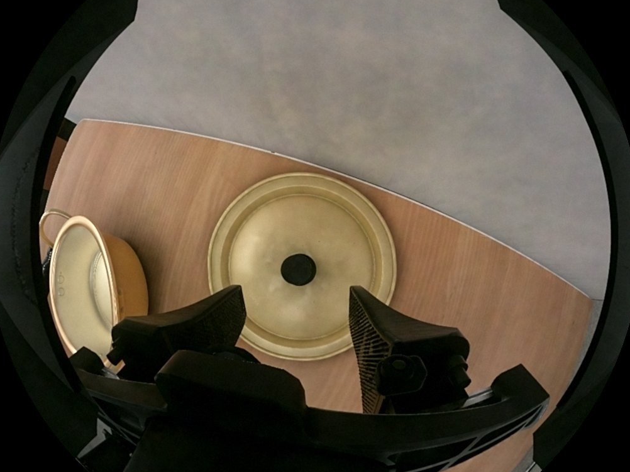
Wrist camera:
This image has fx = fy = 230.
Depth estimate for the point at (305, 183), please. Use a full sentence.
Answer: The camera sees the point at (305, 183) at a depth of 19.4 cm.
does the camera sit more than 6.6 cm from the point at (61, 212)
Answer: yep
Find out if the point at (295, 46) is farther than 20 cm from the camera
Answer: nope
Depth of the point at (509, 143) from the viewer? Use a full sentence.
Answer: The point at (509, 143) lies at roughly 7.7 cm from the camera.
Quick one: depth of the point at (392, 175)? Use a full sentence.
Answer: Relative to the camera, the point at (392, 175) sits at a depth of 17.4 cm.
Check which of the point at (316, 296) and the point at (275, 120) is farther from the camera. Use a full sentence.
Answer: Seen from the camera, of the point at (316, 296) and the point at (275, 120) the further one is the point at (316, 296).
